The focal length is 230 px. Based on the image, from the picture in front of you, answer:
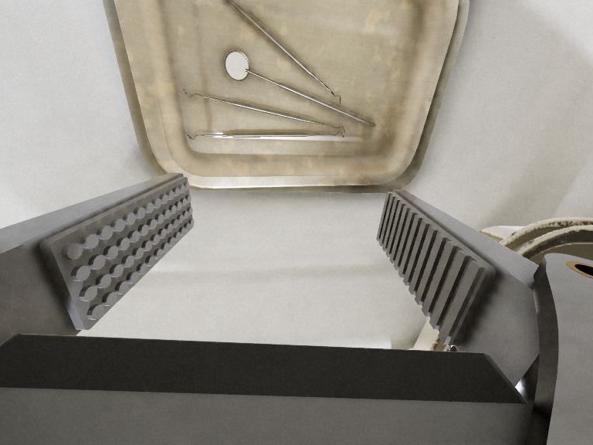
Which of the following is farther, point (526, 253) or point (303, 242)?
point (303, 242)

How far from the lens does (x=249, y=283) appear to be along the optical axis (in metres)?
0.22

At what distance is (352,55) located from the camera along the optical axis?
207 millimetres

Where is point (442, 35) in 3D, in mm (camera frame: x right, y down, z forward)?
(130, -165, 198)

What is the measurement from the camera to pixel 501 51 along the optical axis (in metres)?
0.21

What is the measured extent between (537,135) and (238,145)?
27.8 cm

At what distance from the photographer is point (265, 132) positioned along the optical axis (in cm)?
22.3

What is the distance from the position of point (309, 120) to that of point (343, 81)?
0.05 m

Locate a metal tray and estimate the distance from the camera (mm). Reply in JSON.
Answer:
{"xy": [384, 80], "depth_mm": 224}

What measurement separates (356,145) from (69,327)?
0.26m

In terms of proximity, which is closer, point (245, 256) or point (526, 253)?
point (526, 253)

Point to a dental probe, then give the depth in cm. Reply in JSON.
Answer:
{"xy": [290, 55], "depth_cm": 19.3}

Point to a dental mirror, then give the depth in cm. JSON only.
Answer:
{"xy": [239, 64], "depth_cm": 18.9}

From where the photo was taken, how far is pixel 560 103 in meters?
0.19

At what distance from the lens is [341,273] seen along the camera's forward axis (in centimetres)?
23.3

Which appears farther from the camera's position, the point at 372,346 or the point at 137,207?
the point at 372,346

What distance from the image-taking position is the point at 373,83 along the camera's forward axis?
0.22 m

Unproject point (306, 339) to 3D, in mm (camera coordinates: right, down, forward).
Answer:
(9, 102, 199)

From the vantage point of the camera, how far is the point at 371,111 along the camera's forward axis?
0.24 metres

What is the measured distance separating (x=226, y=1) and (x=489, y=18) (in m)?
0.24
